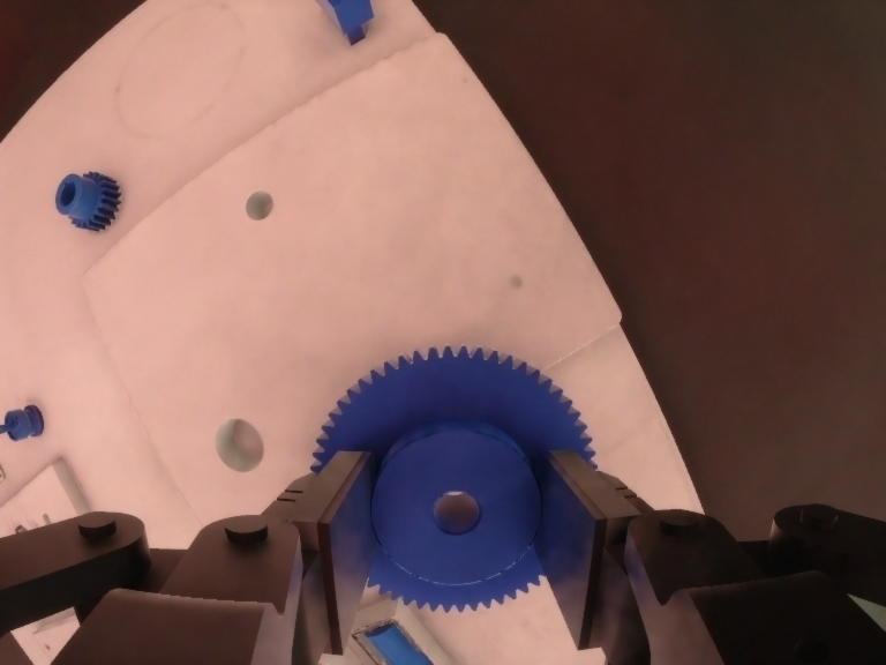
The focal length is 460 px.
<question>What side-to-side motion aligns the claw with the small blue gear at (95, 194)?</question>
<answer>Left 5.1 in.</answer>
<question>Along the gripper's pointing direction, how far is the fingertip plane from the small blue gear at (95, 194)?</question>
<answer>1.8 in.</answer>
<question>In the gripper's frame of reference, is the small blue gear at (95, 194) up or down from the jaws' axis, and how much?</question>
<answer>Up 3.3 in.</answer>
